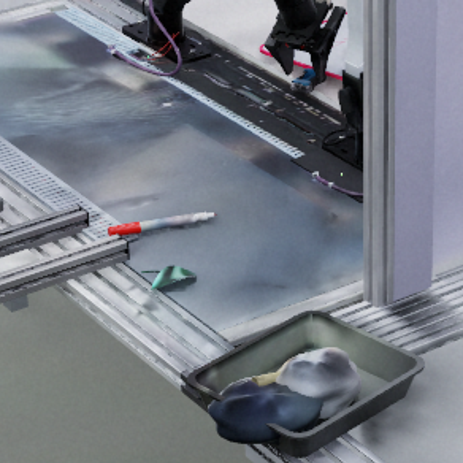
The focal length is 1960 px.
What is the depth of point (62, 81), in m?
3.295
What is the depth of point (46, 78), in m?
3.308
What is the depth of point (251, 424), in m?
2.300
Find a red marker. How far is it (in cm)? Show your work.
Pixel: (176, 222)
Endpoints: (107, 232), (213, 216)
Apparent size = sqrt((213 - 107)**2 + (232 - 216)**2) = 107 px
True size ~ 15.9 cm
Depth = focal length * true size / apparent size = 1960 * 15.9 / 107 = 291.3 cm
